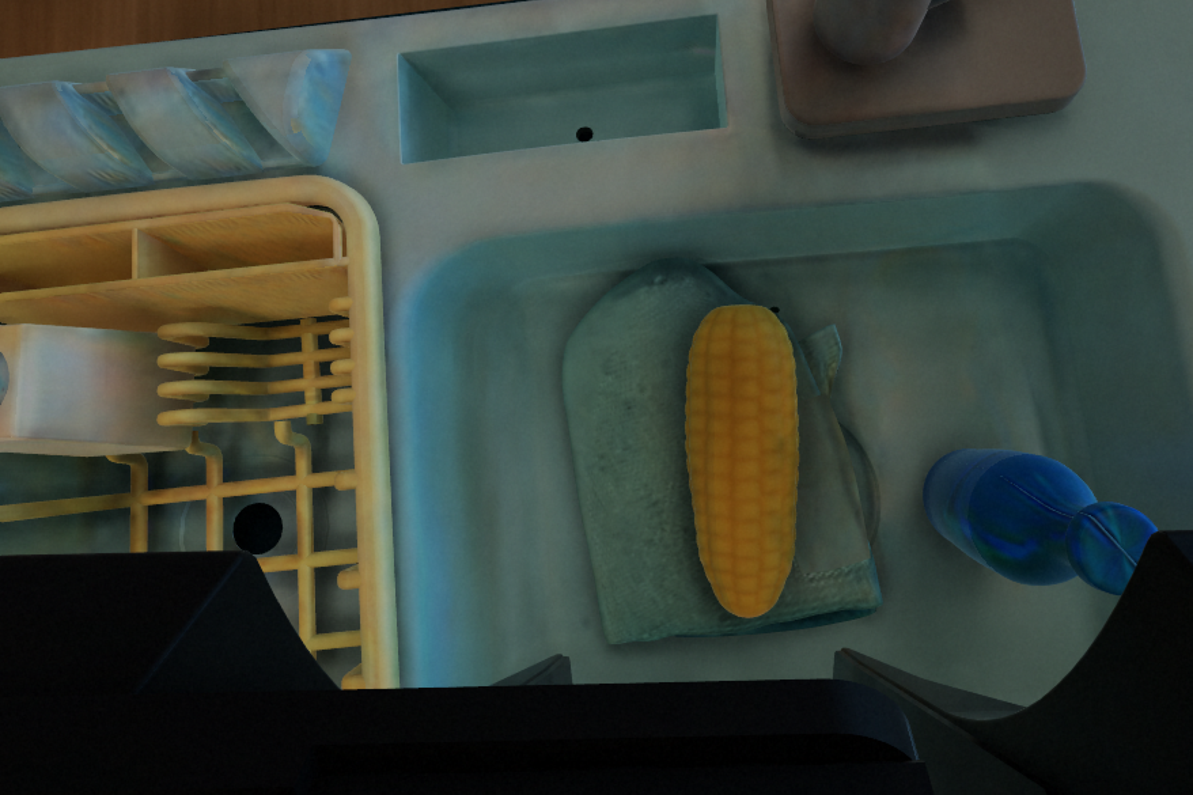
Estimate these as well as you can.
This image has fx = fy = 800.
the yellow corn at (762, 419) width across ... 3.3 centimetres
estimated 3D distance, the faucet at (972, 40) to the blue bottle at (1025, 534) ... 12.7 centimetres
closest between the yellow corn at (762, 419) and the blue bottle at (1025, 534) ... the blue bottle
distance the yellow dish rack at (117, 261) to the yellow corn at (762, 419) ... 19.4 centimetres
